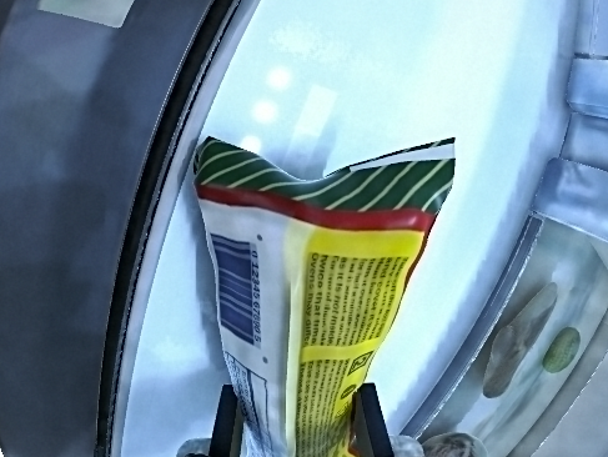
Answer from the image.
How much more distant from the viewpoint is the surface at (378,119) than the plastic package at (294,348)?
about 4.0 cm
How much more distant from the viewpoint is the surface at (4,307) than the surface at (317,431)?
about 2.1 cm
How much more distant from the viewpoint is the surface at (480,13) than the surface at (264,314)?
about 3.7 cm
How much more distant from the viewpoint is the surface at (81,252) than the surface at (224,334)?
about 3.4 cm
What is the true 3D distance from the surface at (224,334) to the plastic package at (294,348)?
about 3.0 cm
